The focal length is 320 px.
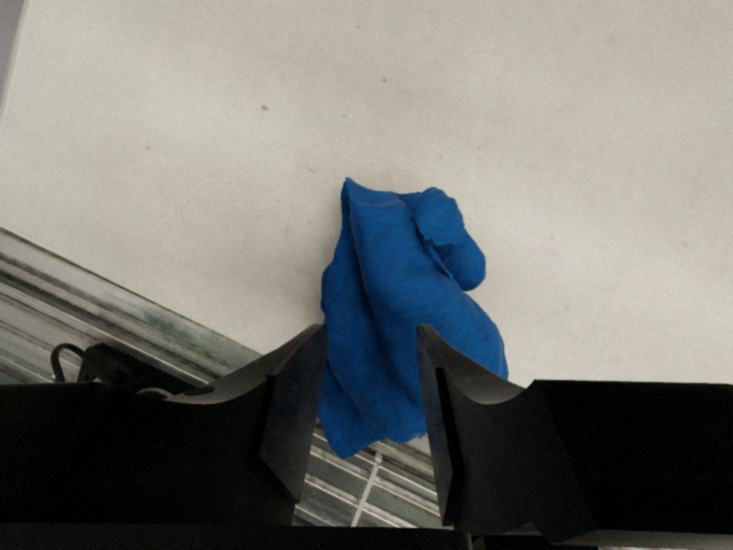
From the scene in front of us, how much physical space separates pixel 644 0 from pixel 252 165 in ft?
1.080

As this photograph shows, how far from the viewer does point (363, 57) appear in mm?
268

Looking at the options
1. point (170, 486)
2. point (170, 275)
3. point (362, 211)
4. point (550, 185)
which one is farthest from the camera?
point (170, 275)

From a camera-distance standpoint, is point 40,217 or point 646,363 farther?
point 40,217

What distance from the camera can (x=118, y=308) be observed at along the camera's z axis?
1.156ft

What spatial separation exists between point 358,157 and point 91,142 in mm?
260

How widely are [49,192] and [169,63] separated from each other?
178mm

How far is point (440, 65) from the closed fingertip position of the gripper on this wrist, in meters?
0.232

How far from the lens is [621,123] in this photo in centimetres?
24.8

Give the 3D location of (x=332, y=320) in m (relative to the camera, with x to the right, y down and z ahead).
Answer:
(-0.021, 0.028, 0.198)

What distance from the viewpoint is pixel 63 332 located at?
33.9 centimetres

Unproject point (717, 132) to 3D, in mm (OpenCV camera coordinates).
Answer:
(262, -106, 241)

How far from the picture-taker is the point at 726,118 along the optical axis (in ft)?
0.785

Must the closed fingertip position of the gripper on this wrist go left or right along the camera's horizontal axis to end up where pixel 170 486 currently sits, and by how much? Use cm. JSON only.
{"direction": "left", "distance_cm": 3.0}

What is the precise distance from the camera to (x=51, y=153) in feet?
1.036

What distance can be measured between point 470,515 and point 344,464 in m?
0.276

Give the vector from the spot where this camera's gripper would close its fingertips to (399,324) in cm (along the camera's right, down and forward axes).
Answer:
(1.8, 0.6, 3.6)

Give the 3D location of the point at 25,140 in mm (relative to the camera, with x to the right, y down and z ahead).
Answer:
(-336, -132, 318)

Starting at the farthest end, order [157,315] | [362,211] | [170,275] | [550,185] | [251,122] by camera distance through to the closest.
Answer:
1. [157,315]
2. [170,275]
3. [251,122]
4. [550,185]
5. [362,211]

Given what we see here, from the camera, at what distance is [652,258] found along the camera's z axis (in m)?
0.255

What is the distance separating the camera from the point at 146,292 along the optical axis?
0.317m

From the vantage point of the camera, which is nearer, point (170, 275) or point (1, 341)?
point (170, 275)

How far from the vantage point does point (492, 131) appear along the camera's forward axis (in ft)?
0.857

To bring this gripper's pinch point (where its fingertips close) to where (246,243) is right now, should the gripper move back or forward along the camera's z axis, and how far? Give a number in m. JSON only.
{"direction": "forward", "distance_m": 0.156}

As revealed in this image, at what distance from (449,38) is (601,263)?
0.715ft

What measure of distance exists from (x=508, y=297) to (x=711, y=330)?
0.156 meters
